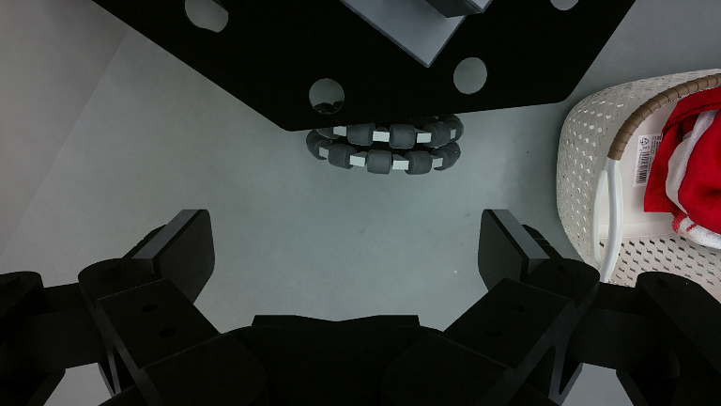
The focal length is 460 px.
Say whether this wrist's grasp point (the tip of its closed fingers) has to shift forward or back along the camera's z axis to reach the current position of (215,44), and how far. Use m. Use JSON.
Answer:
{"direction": "forward", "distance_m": 0.179}

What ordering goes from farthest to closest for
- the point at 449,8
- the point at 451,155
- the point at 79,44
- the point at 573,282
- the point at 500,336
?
the point at 79,44 > the point at 451,155 > the point at 449,8 > the point at 573,282 > the point at 500,336

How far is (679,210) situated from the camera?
1.690ft

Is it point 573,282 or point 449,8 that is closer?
point 573,282

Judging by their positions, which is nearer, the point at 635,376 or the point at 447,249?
the point at 635,376

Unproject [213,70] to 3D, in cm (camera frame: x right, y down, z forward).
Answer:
(-10.8, -9.8, 33.6)

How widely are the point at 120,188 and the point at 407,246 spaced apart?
347 millimetres

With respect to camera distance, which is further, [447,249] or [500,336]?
[447,249]

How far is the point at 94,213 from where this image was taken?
1.781ft

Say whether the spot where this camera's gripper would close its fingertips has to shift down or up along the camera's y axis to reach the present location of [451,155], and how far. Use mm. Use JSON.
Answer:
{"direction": "up", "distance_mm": 51}

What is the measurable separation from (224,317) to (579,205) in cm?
44.5

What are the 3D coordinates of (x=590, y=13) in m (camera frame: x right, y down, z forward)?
(0.165, -0.136, 0.329)

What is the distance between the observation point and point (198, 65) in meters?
0.335

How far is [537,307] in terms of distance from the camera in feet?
0.252

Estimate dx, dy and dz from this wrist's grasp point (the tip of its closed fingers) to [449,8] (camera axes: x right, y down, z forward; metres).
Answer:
(0.060, -0.129, 0.132)

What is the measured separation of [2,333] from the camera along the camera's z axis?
0.083 meters

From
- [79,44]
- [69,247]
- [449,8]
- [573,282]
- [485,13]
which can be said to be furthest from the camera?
[69,247]

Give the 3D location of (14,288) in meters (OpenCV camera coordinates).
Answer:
(-0.070, 0.017, 0.092)

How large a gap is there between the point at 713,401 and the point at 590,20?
12.88 inches

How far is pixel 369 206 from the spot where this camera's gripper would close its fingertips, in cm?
39.7

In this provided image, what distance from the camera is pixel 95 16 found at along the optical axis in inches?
18.44

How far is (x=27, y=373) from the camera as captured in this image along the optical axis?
0.096 m

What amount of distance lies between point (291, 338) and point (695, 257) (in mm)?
592

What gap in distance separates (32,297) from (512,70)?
32.9 cm

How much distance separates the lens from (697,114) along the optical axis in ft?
1.576

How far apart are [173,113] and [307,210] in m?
0.184

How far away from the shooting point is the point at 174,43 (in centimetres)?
33.0
